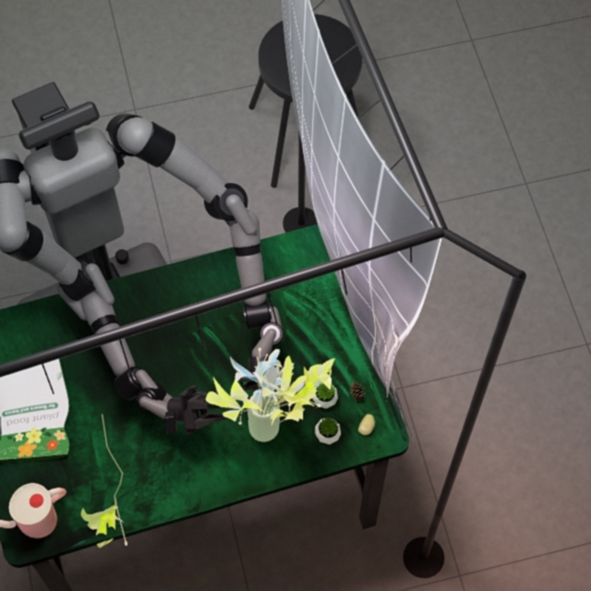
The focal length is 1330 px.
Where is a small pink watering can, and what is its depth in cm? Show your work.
Pixel: (35, 510)
Opposite edges: (10, 501), (56, 515)
Span in the image = √((56 - 10)² + (515 - 501)²) = 48 px
Real span ≈ 11.6 cm
Distance = focal length · real span / span in the image = 1330 · 11.6 / 48 = 321.4 cm
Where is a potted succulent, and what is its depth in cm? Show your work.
Pixel: (330, 433)
Opposite edges: (327, 417), (327, 444)
Span in the image = 444 - 417 = 27 px
Real span ≈ 6.5 cm
Distance = focal length · real span / span in the image = 1330 · 6.5 / 27 = 320.2 cm
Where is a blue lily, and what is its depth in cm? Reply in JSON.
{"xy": [260, 367], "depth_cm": 305.1}
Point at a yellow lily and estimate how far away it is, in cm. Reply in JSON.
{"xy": [223, 401], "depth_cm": 300.1}
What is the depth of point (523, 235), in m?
4.305
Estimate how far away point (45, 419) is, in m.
3.216
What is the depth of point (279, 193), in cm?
437.3
